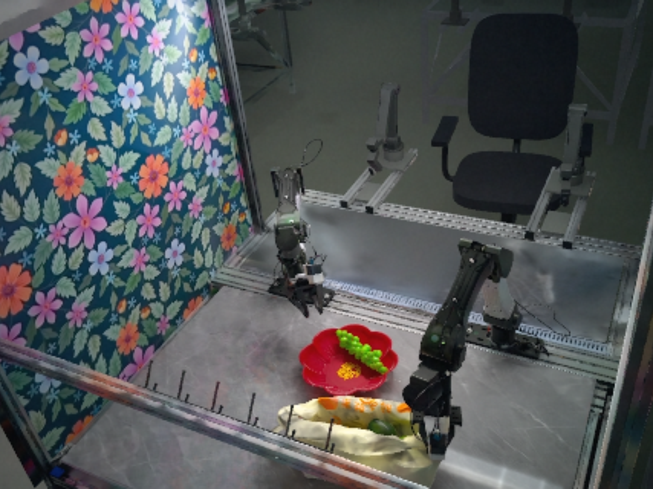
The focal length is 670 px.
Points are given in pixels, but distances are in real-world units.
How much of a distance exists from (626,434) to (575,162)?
1572 mm

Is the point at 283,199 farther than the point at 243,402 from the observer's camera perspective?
Yes

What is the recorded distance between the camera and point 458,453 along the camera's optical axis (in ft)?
4.976

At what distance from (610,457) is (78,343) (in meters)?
1.330

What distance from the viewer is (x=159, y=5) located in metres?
1.707

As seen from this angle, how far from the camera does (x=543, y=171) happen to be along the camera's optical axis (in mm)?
3023

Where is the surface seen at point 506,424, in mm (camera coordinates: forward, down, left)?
(1569, 419, -421)

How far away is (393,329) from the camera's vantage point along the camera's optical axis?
6.133 ft

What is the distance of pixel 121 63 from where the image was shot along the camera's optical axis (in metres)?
1.630

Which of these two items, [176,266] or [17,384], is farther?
[176,266]

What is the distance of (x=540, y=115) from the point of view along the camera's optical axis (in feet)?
9.974

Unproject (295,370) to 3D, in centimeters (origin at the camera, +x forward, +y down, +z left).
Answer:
(177.8, 33.3, 8.1)

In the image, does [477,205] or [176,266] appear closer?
[176,266]

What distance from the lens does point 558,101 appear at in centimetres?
298.7

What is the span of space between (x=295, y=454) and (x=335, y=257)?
1.139 m

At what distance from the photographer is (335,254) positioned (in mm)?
2179

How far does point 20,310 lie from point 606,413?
1.383 metres
